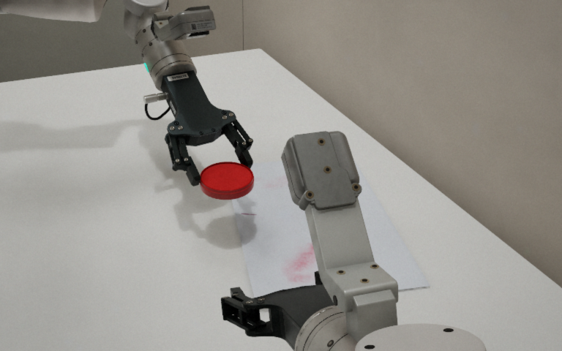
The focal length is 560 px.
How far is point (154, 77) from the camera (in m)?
0.715
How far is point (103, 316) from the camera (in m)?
0.595
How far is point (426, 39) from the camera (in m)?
0.784
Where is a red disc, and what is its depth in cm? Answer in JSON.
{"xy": [233, 182], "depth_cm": 65.7}
